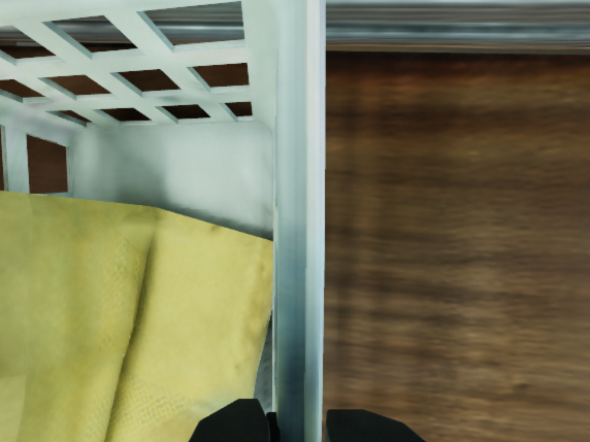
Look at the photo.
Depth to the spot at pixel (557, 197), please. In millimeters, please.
134
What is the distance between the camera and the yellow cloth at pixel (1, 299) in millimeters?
86
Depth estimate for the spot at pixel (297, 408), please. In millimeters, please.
67
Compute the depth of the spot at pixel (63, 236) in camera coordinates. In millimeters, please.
97
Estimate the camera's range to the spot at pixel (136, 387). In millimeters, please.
118
